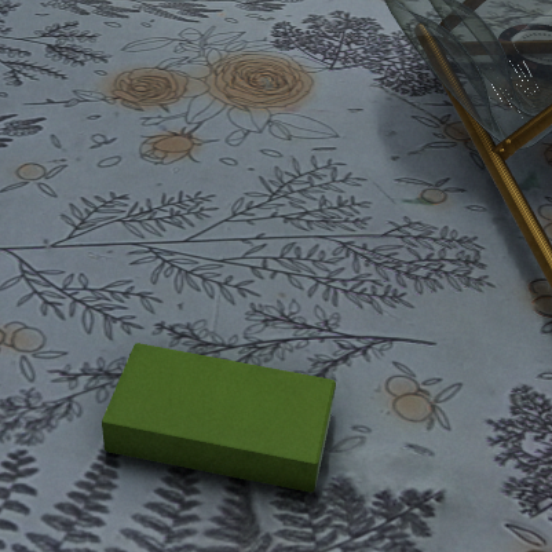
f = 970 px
Query: Is the surface at (344, 90) more in the foreground than the green block at (277, 450)?
Result: no
Query: Looking at this photo, what's the depth of the surface at (51, 157)?
Result: 32.6cm
Query: What is the Euclidean distance between the green block at (277, 450) and the surface at (196, 493)?
Result: 2.3cm
Query: Find the depth of the surface at (196, 251).
Result: 29.5cm
